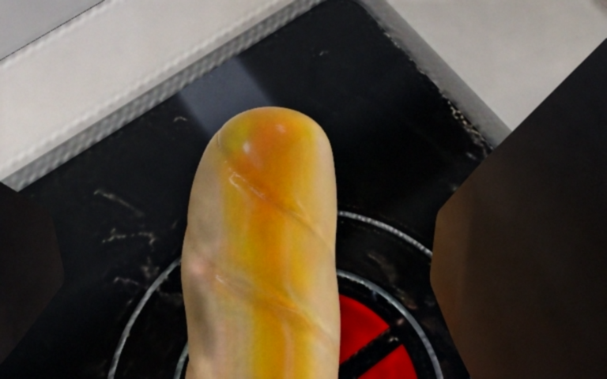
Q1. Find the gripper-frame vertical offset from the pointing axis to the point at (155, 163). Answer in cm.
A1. For the arm to point straight at the point at (155, 163), its up/down shift in the tool frame is 1.1cm down.

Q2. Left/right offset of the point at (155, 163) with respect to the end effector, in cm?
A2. The lateral shift required before the jaws line up with the point at (155, 163) is 3.0cm left.

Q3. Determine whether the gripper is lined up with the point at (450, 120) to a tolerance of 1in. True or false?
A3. false

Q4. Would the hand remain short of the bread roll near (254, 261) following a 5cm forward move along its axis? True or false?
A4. false

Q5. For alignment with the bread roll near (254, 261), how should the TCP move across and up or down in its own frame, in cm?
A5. To line the gripper up with the bread roll near (254, 261) in its own frame, it should move 0.1cm left and 1.4cm down.

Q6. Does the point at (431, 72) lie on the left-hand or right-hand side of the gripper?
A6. Relative to the gripper, the point at (431, 72) is on the right.

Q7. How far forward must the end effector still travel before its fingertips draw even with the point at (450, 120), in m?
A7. Along the gripper's pointing direction, the point at (450, 120) lies ahead of the fingertips by 0.067m.

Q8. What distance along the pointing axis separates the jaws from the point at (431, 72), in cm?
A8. Along the gripper's pointing direction, the point at (431, 72) lies ahead of the fingertips by 7.6cm.

